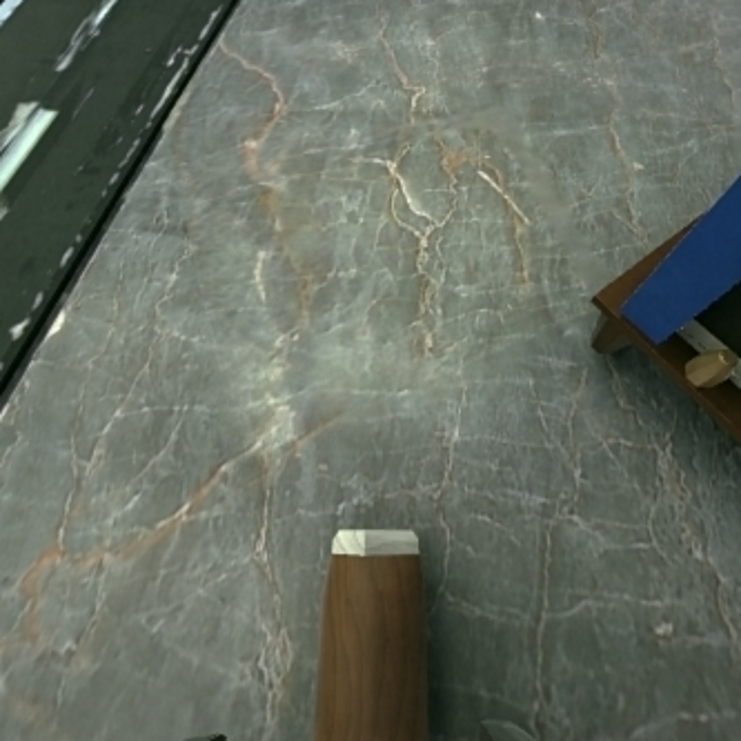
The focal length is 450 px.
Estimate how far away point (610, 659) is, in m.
0.124
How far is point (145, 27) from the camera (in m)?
0.238
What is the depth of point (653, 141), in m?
0.196
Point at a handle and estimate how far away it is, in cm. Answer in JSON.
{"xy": [352, 735], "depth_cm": 9.8}
